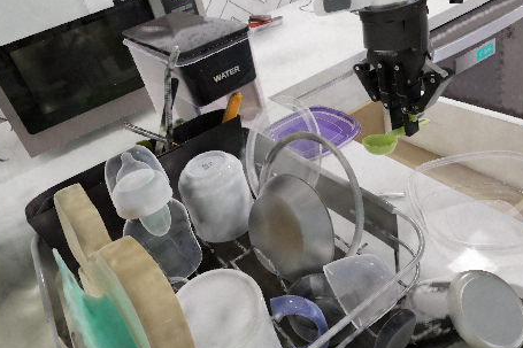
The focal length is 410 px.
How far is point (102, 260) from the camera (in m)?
0.302
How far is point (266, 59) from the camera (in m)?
1.222
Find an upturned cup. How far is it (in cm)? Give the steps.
Pixel: (215, 184)
Edge pixels: (202, 152), (229, 239)
Size in the image = √((229 - 202)² + (239 - 152)²) = 91 px
True size ≈ 11.3 cm
Depth = focal length × true size / size in the image = 410 × 11.3 / 91 = 50.9 cm
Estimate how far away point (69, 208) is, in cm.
39.1
